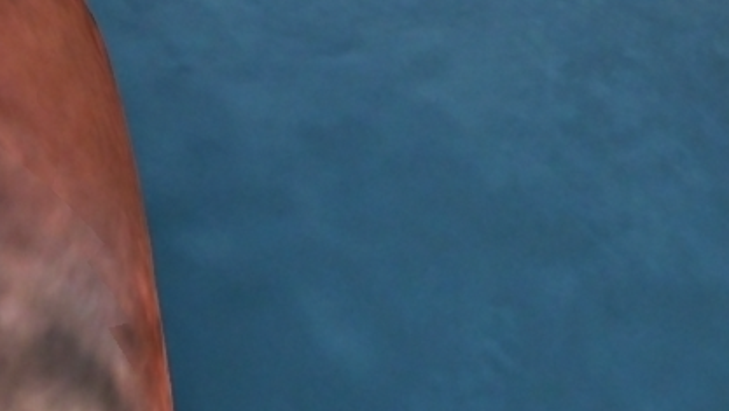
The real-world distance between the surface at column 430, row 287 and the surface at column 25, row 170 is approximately 0.11 meters.
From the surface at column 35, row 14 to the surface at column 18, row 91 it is 0.01 meters.
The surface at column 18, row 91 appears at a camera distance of 0.12 meters.
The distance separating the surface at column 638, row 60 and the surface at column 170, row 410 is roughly 0.18 meters.
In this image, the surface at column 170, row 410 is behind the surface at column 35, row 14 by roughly 0.02 meters.
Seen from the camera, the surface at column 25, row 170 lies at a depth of 0.12 meters.
